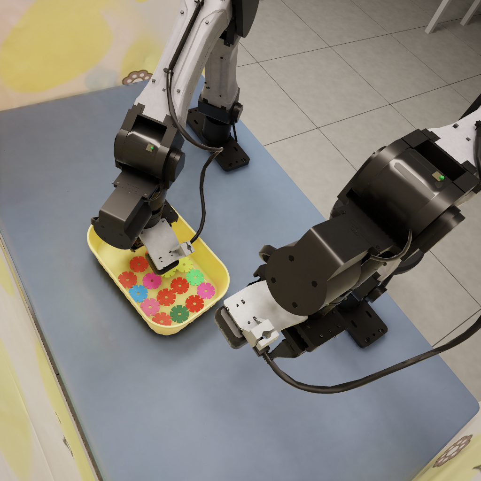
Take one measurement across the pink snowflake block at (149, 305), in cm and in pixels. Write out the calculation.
Actual size ≈ 3.3 cm
Endpoints: (144, 299), (156, 313)
Apparent size = √((156 − 144)² + (313 − 299)²) = 18 px
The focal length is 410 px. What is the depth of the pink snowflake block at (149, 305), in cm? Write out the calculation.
Depth = focal length × actual size / apparent size = 410 × 3.3 / 18 = 75.2 cm
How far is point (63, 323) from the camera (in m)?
0.663
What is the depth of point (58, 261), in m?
0.719
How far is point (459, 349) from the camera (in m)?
1.660
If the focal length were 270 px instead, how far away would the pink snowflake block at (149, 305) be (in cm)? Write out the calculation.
Depth = focal length × actual size / apparent size = 270 × 3.3 / 18 = 49.5 cm
